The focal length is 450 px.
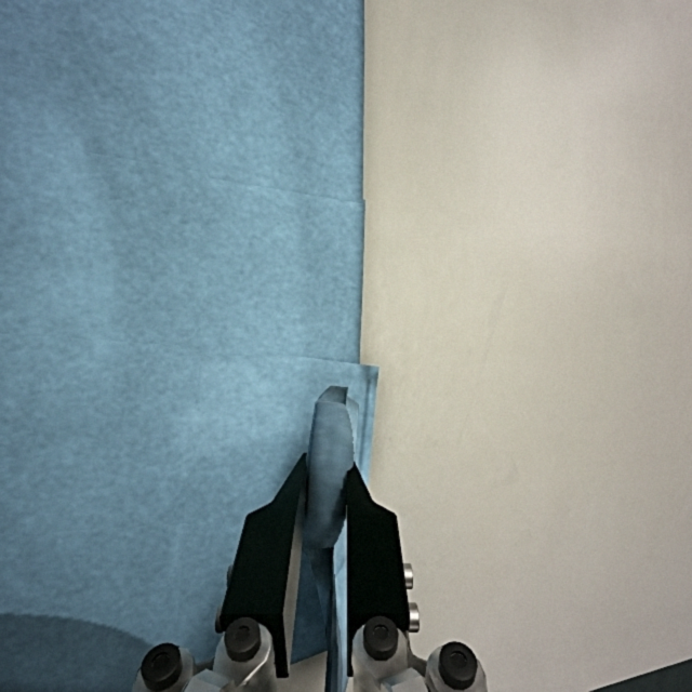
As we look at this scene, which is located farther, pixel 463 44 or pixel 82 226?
pixel 463 44

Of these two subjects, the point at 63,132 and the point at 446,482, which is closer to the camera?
the point at 63,132

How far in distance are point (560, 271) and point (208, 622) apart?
0.25 m

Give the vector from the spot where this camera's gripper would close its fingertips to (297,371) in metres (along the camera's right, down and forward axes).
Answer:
(-0.015, -0.024, 0.048)

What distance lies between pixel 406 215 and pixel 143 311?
0.429 feet

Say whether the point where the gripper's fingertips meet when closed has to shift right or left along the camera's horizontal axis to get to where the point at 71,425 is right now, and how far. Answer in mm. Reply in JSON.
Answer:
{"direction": "left", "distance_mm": 94}

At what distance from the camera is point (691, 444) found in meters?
0.30

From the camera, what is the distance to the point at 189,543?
0.18 metres

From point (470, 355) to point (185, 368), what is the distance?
141mm

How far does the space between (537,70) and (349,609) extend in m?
0.30

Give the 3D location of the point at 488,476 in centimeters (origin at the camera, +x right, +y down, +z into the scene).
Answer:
(7.5, 6.8, 23.8)

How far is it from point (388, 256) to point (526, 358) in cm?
9.8

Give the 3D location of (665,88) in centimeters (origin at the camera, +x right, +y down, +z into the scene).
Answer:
(21.5, -17.4, 30.5)

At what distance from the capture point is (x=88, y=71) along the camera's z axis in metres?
0.17

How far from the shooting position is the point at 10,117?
16.2 centimetres

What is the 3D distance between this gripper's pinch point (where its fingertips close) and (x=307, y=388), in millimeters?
53

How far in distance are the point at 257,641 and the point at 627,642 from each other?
29.3 cm

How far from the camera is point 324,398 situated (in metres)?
0.15

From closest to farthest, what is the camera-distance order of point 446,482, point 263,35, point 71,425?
point 71,425
point 263,35
point 446,482

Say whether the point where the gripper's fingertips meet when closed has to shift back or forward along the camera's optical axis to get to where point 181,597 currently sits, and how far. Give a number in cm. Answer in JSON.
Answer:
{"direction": "forward", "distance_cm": 2.9}

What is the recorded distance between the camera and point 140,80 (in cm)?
17.9

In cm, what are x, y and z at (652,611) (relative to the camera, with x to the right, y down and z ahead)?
(18.9, 16.3, 27.8)

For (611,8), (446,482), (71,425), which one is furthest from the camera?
(611,8)

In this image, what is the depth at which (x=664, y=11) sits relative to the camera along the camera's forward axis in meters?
0.31

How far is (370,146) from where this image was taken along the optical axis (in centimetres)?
22.1

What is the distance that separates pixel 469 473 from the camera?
23.4cm

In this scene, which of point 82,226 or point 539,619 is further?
point 539,619
